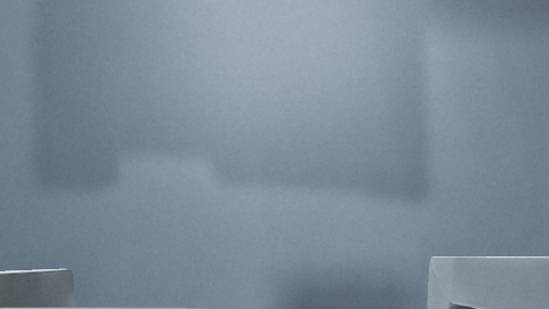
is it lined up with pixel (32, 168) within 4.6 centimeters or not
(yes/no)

No

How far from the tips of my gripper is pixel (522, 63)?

12.5 centimeters

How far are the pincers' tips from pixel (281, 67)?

8.9 centimeters

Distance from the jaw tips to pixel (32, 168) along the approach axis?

6.7 centimeters

